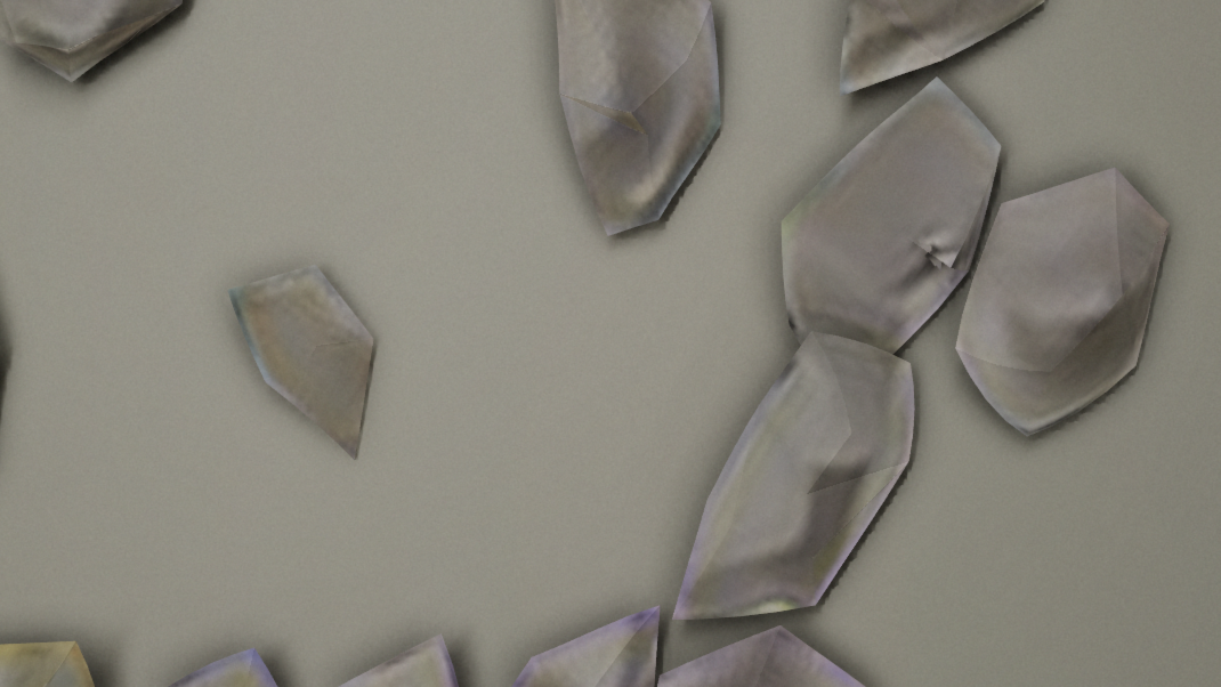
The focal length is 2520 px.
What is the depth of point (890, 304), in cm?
28.9
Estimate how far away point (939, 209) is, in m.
0.288
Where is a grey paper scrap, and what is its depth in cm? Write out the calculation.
Location: (775, 544)
Endpoints: (723, 617), (883, 350)
Size in pixels = √((883 − 723)² + (617 − 350)²) = 311 px
True size ≈ 3.5 cm
Distance = focal length × true size ÷ size in pixels = 2520 × 3.5 ÷ 311 = 28.4 cm
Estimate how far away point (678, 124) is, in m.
0.293
